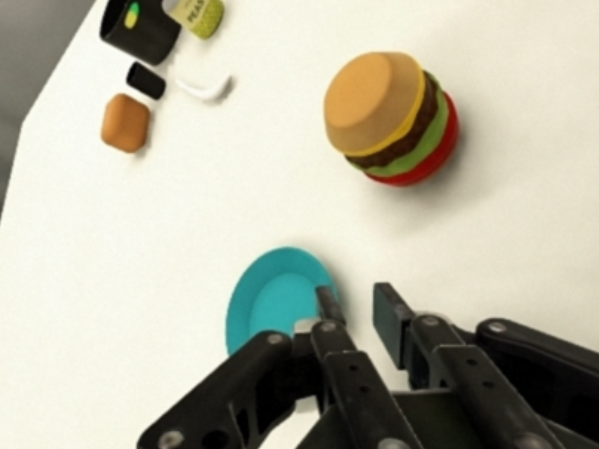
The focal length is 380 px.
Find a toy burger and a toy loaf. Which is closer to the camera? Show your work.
Toy burger: at (400, 143), depth ≈ 17.0 cm
Toy loaf: at (128, 128), depth ≈ 45.6 cm
Compare the depths: 17.0 < 45.6
Answer: toy burger
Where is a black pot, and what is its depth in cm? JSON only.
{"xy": [131, 20], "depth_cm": 44.2}
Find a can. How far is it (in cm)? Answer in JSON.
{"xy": [201, 20], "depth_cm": 39.6}
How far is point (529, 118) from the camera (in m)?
0.172
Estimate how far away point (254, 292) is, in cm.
26.9
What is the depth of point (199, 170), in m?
0.371
